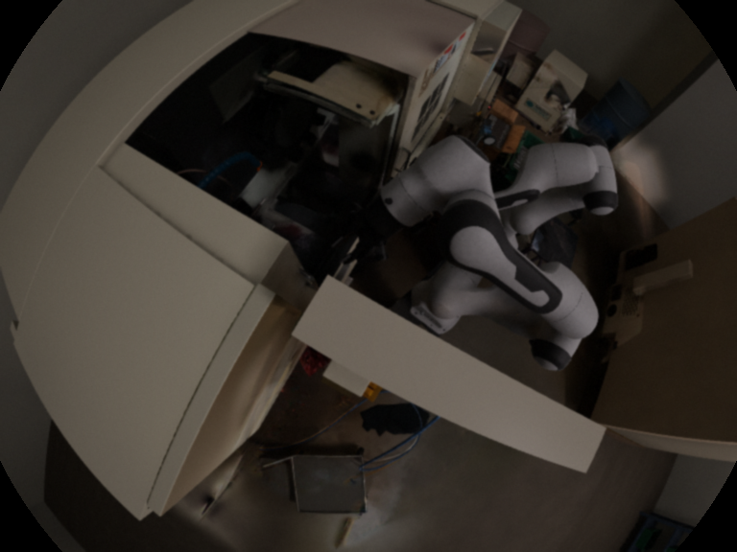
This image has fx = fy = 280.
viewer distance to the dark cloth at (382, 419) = 1.626 meters
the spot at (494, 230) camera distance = 0.348 meters
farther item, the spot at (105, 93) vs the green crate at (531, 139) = the green crate at (531, 139)
